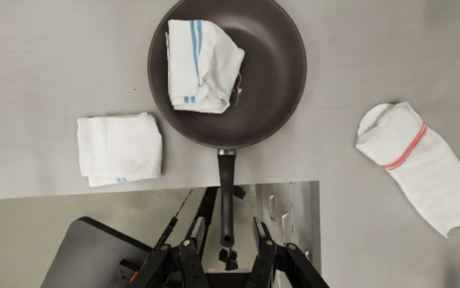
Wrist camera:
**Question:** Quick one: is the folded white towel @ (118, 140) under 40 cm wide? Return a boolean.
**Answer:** True

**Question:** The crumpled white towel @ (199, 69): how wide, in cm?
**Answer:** 15 cm

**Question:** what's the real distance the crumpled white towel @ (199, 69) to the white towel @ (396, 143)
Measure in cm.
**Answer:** 46 cm

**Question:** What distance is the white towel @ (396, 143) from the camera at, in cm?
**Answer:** 30 cm

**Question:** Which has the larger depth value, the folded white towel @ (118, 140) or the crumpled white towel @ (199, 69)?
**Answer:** The folded white towel

